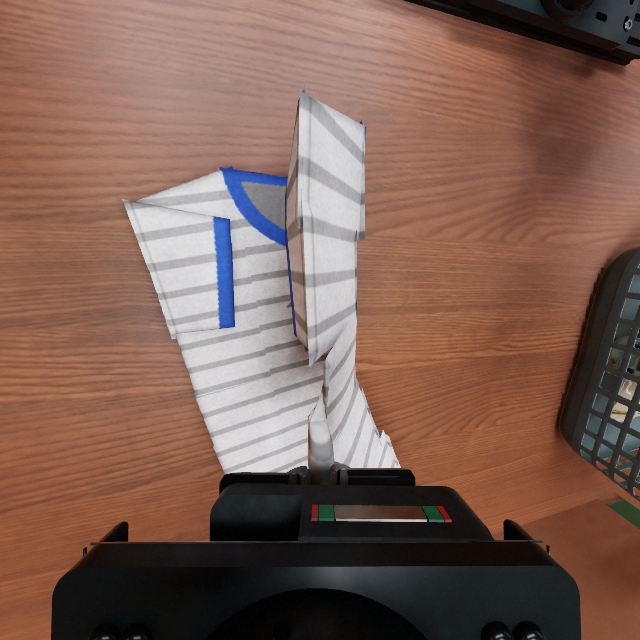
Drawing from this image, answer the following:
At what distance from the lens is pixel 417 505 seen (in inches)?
2.72

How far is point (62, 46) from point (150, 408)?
0.30 m

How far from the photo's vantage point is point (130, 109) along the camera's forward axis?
21.4 cm

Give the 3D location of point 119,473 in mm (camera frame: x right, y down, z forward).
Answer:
(-216, 165, 289)

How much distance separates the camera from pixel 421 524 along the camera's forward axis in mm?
62

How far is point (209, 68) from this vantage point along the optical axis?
0.22 metres

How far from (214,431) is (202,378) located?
0.218ft

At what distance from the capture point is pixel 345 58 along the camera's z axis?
0.24 metres

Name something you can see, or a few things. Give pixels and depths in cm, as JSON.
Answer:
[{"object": "grey plastic basket", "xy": [622, 305], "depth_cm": 36.6}]

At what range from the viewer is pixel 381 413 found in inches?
14.22

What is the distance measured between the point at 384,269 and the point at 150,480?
0.35m

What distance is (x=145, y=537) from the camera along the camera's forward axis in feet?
1.04

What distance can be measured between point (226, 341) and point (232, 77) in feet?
0.76

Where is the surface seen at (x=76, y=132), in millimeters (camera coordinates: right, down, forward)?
(-190, -146, 209)

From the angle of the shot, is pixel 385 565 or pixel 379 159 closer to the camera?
pixel 385 565

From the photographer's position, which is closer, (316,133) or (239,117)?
(316,133)

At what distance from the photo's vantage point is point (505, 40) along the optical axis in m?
0.28

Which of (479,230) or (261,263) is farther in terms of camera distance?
(479,230)
